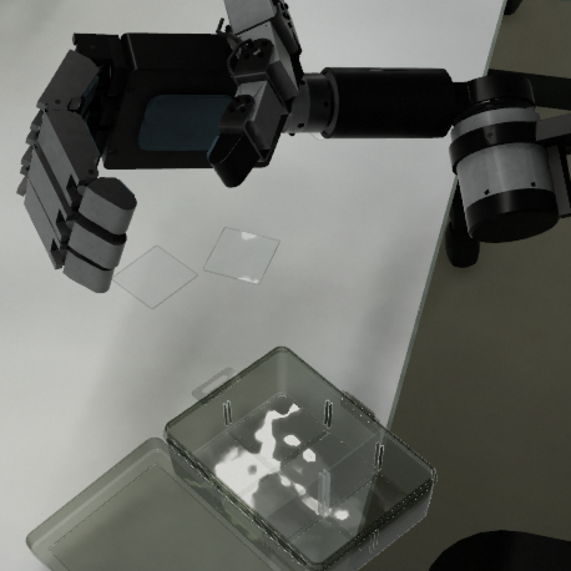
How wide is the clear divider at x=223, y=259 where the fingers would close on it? 0.05 metres
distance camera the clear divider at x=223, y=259 1.46 metres
